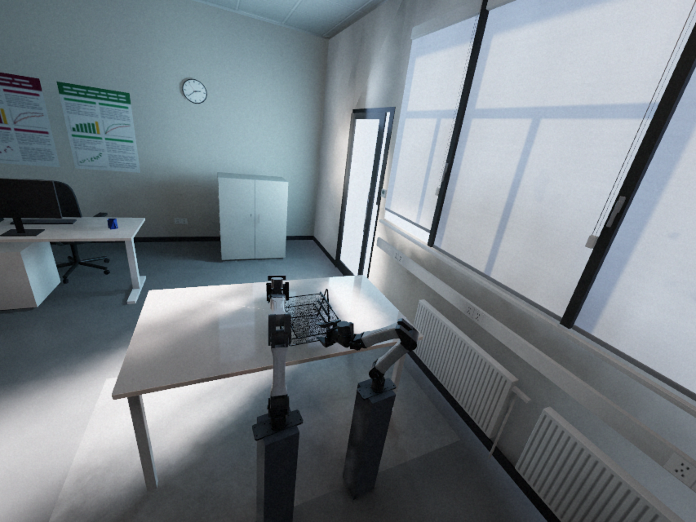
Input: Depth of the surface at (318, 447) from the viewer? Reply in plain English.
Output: Relative to the camera, the surface at (318, 447) sits at a depth of 1.96 meters.
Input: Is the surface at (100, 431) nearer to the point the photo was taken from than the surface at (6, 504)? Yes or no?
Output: No.
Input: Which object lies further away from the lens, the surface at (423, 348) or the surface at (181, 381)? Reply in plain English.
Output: When the surface at (423, 348) and the surface at (181, 381) are compared by camera distance, the farther is the surface at (423, 348).
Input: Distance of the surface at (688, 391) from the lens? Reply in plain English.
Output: The estimated depth of the surface at (688, 391) from the camera is 1.11 meters.
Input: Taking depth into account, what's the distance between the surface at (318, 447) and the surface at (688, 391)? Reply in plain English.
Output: The surface at (318, 447) and the surface at (688, 391) are 1.89 meters apart.
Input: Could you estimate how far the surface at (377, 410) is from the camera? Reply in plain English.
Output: The camera is separated from the surface at (377, 410) by 1.46 meters.
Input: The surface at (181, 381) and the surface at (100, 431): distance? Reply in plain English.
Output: The Euclidean distance from the surface at (181, 381) to the surface at (100, 431) measures 1.05 meters.
